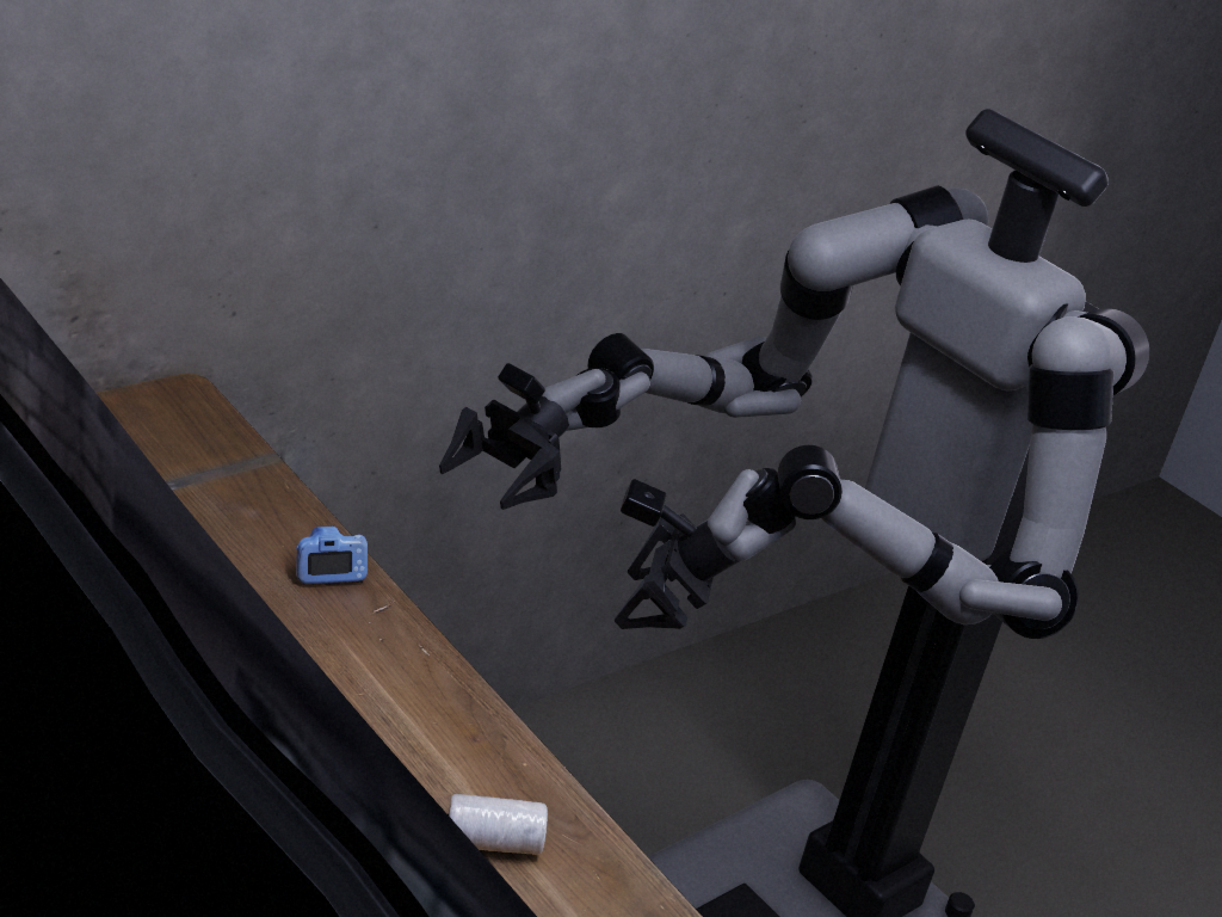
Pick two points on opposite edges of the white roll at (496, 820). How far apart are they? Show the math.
True span: about 5.2 cm
Endpoints: (494, 851), (499, 797)
Span in pixels = sqrt((499 - 494)^2 + (851 - 797)^2) = 54 px
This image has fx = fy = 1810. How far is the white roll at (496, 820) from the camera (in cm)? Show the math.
Distance from the camera = focal length * true span / span in pixels = 1810 * 5.2 / 54 = 174.3 cm
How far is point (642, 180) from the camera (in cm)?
275.0
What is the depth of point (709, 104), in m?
2.748
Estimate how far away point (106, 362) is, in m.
2.340
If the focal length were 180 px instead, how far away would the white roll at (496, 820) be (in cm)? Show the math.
Distance from the camera = focal length * true span / span in pixels = 180 * 5.2 / 54 = 17.3 cm
